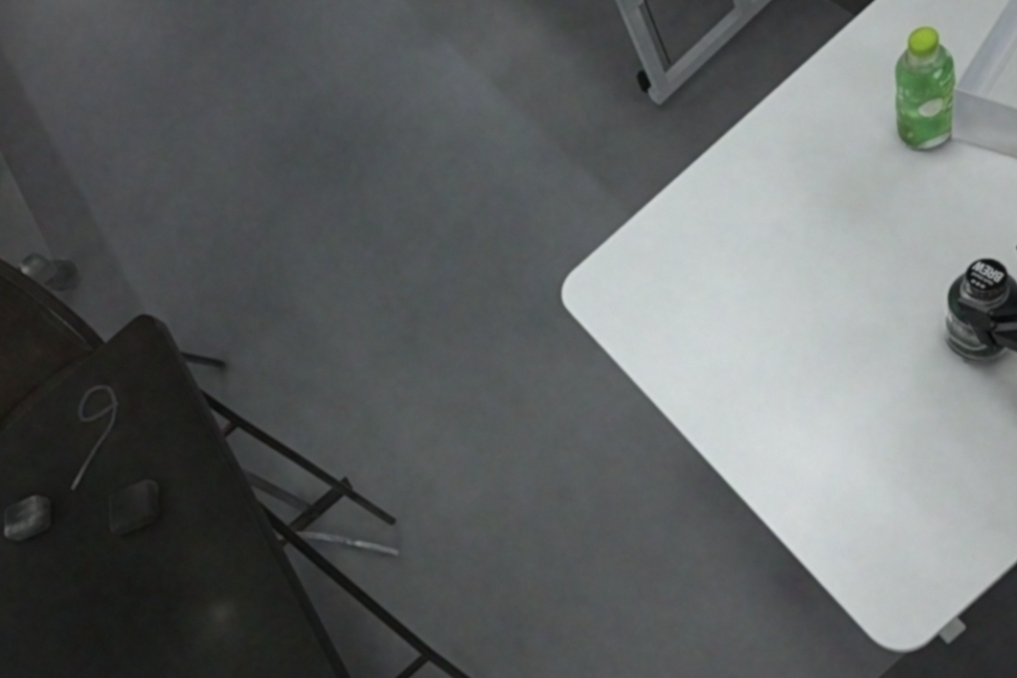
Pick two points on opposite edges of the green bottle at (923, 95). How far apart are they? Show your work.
Actual span ≈ 5.9 cm
Edge pixels: (895, 97), (952, 95)
Span in the image = √((952 − 895)² + (97 − 95)²) = 57 px
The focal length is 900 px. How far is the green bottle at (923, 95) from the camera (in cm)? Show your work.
Depth = focal length × actual span ÷ span in the image = 900 × 5.9 ÷ 57 = 93.2 cm
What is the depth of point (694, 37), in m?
2.240
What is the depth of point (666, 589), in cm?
176.2
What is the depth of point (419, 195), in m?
2.345
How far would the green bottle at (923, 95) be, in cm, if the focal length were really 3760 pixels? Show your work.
Depth = focal length × actual span ÷ span in the image = 3760 × 5.9 ÷ 57 = 389.2 cm
